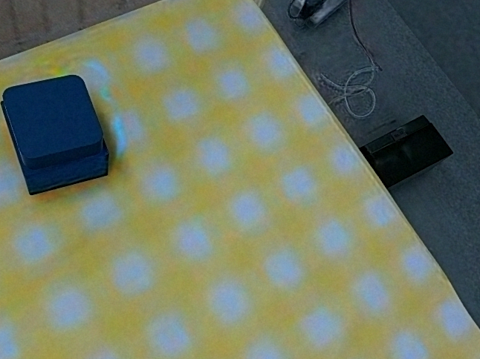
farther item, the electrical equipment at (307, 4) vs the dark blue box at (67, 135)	The electrical equipment
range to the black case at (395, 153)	1.3 metres
